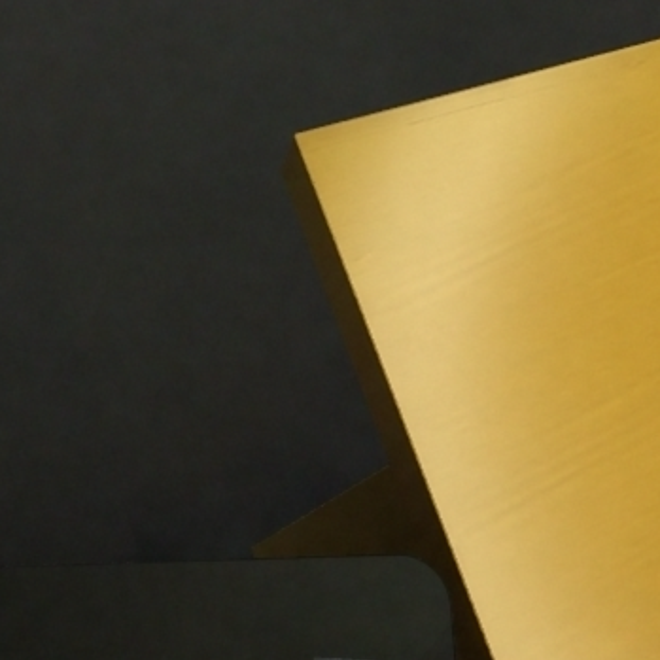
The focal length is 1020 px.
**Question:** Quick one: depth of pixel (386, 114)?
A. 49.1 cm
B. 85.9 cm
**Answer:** A.

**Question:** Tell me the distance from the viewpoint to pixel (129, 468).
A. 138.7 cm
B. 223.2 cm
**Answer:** A.

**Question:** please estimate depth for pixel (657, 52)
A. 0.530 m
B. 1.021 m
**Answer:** A.

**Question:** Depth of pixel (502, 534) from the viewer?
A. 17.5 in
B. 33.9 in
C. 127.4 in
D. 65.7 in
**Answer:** A.

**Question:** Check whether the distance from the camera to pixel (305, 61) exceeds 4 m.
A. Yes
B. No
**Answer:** B.

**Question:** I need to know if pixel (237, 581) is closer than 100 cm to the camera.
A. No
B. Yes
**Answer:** B.

